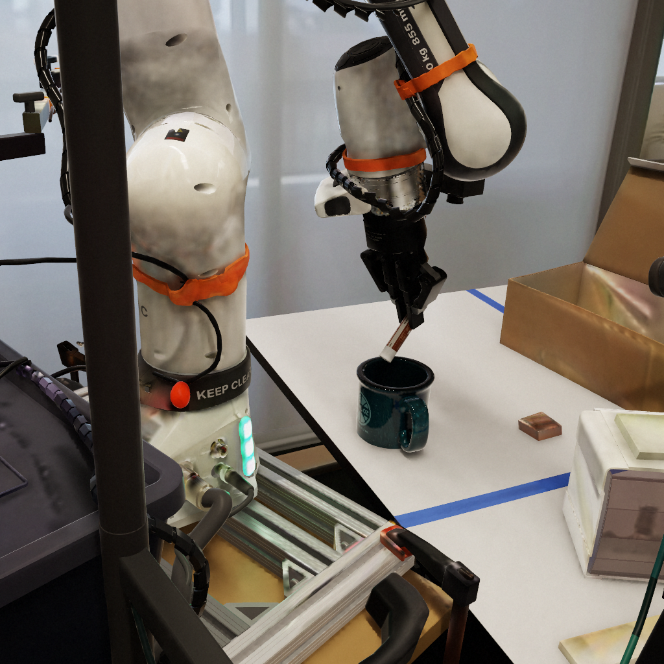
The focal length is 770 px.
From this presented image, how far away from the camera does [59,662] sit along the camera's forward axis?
22.29 inches

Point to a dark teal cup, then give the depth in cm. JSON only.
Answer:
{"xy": [403, 414], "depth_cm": 99.8}

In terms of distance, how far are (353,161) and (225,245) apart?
0.226 metres

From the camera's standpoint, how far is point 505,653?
0.716m

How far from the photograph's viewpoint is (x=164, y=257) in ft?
2.230

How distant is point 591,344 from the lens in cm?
118.1

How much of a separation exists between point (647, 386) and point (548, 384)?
0.157 m

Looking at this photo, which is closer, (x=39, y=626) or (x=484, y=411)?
(x=39, y=626)

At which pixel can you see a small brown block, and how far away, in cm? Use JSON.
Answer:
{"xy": [542, 421], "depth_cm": 107.3}

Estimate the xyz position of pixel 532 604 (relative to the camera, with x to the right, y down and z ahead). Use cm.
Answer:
(20.2, 27.6, 77.4)

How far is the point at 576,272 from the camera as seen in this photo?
4.575 ft

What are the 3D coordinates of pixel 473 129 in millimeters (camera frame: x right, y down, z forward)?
(135, -194, 734)

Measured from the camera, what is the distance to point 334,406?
3.683ft

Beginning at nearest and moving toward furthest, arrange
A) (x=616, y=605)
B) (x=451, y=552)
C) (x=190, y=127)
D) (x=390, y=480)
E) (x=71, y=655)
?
(x=71, y=655), (x=190, y=127), (x=616, y=605), (x=451, y=552), (x=390, y=480)

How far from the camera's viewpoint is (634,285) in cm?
131.8

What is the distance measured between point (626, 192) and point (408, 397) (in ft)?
2.161

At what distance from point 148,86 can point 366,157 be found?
0.249 m

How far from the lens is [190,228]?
0.635 meters

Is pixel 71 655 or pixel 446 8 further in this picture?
pixel 446 8

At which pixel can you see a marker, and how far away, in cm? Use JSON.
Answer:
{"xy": [397, 340], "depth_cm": 99.7}
